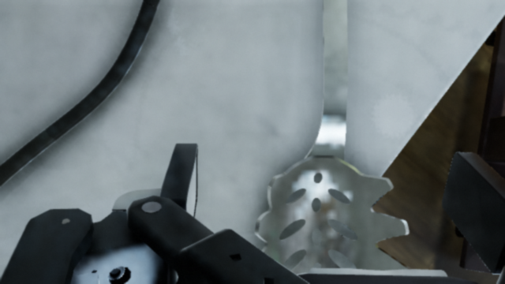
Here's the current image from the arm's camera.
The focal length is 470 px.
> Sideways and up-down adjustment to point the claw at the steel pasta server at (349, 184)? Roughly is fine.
1 in to the right and 1 in down
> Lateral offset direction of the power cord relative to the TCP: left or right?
Left
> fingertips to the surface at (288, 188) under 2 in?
Yes
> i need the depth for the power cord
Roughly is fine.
About 8 in
